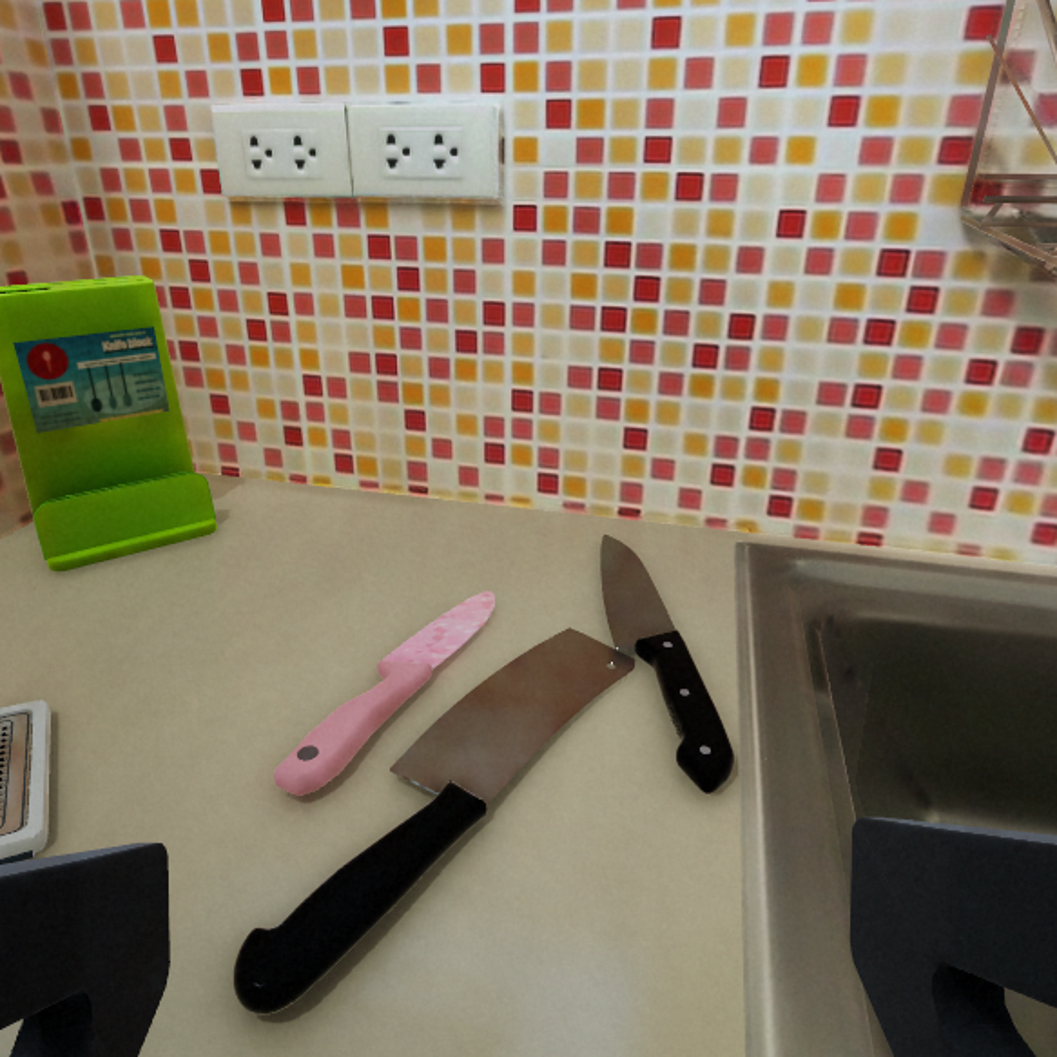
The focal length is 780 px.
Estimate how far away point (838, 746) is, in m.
0.445
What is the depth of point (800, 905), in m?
0.343
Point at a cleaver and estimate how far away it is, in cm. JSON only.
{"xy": [343, 911], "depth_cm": 32.1}
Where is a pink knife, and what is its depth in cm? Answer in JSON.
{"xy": [455, 628], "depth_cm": 53.4}
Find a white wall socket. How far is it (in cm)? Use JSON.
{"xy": [457, 147], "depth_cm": 59.8}
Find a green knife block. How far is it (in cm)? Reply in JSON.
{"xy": [84, 339], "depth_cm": 61.2}
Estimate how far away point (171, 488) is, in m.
0.658
